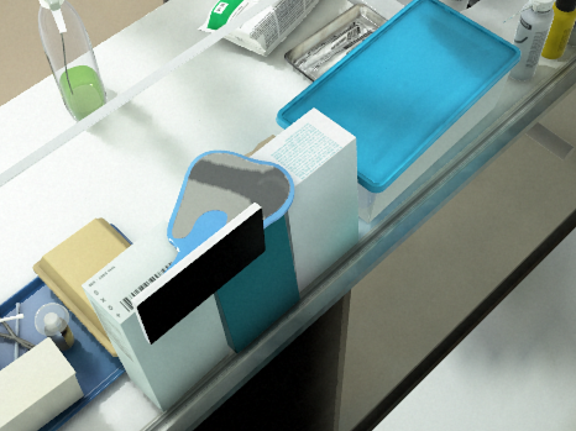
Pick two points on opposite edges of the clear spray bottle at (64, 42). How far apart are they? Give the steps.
True size: about 6.6 cm
Opposite edges: (44, 49), (88, 34)
Size in the image = sqrt((88 - 44)^2 + (49 - 34)^2) = 46 px
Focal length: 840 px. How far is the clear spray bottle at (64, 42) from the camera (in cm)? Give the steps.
Depth = focal length * true size / size in the image = 840 * 6.6 / 46 = 120.5 cm
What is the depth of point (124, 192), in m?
1.266
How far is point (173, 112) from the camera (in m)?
1.351
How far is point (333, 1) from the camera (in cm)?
149.1
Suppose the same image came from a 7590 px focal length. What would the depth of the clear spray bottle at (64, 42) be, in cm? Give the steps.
Depth = focal length * true size / size in the image = 7590 * 6.6 / 46 = 1089.0 cm
